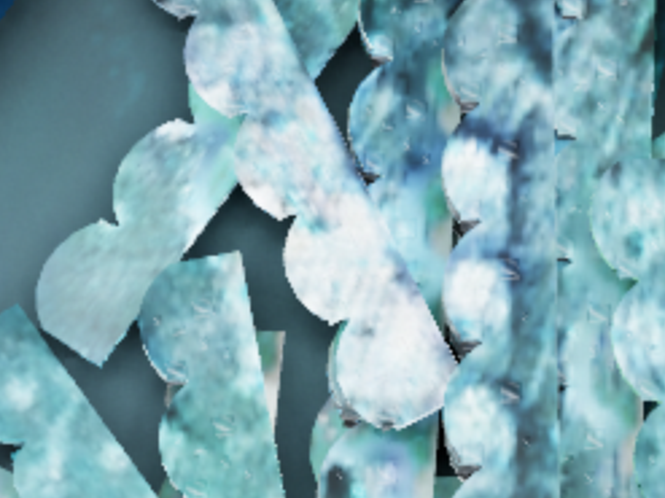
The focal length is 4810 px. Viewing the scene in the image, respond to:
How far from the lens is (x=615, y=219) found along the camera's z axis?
0.96 metres

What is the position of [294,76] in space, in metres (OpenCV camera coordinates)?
(-0.008, -0.035, 0.986)

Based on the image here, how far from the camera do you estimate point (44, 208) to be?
0.99 metres

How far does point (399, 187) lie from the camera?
0.97 metres

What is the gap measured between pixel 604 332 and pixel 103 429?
0.334 feet

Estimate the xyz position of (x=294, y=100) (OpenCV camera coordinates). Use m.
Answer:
(-0.008, -0.030, 0.984)

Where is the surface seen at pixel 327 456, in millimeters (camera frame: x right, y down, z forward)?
(-1, 41, 952)

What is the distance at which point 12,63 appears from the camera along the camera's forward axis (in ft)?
3.30

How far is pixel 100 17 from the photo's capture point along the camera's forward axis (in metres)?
1.01

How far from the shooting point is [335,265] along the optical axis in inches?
38.03

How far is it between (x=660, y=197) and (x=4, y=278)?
136 mm

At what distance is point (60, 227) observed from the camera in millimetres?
991

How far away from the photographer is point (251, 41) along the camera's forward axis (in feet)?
3.25

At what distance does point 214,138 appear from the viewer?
0.99 metres
